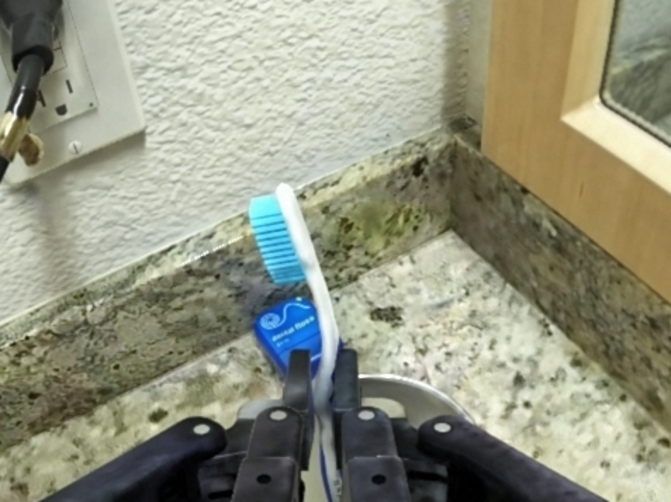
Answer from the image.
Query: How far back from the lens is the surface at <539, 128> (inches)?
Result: 12.0 inches, roughly.
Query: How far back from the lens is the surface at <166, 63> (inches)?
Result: 10.6 inches, roughly.
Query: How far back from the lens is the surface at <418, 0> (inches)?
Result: 12.6 inches, roughly.
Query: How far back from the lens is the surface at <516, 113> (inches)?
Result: 12.5 inches, roughly.
